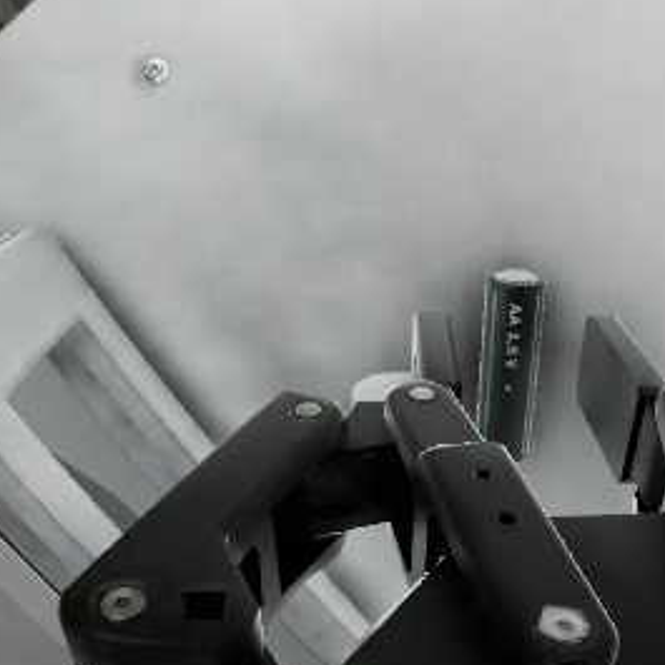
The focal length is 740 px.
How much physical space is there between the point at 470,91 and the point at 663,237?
0.198 feet

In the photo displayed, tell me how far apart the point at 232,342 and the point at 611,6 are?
124mm

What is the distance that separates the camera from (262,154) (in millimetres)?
170

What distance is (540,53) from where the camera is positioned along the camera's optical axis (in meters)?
0.155

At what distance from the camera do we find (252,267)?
0.594ft

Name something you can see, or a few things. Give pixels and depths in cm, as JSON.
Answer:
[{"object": "battery", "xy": [518, 289], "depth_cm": 16.3}]

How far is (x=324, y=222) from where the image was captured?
175mm

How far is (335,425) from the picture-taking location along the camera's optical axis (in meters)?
0.112

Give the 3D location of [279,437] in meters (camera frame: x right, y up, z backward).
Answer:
(-0.008, -0.015, -0.108)

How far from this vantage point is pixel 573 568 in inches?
2.94

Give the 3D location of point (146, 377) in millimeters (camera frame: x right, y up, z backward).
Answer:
(-48, -11, -188)

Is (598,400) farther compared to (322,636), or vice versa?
(322,636)

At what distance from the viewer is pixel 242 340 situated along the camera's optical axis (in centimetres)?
18.9

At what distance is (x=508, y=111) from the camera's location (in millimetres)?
161

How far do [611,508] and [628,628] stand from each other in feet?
0.461

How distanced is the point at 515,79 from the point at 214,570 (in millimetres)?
127
